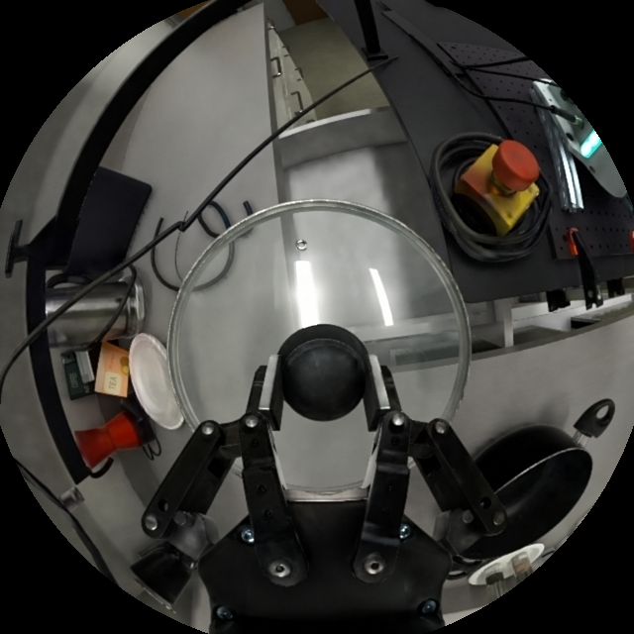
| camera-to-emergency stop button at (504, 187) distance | 0.143m |
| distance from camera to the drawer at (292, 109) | 0.577m |
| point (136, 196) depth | 0.388m |
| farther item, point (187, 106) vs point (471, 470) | point (187, 106) |
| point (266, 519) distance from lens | 0.050m |
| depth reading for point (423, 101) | 0.208m |
